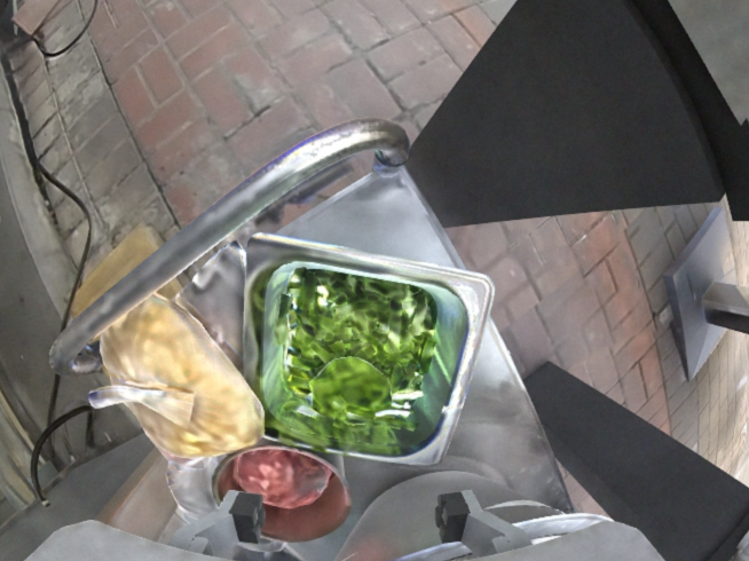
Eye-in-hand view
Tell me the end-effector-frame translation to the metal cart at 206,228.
Left 7.4 centimeters, up 12.1 centimeters, forward 4.8 centimeters
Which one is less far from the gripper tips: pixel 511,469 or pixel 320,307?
Pixel 320,307
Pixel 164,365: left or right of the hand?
Left
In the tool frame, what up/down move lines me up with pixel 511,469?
Down 13.1 centimeters
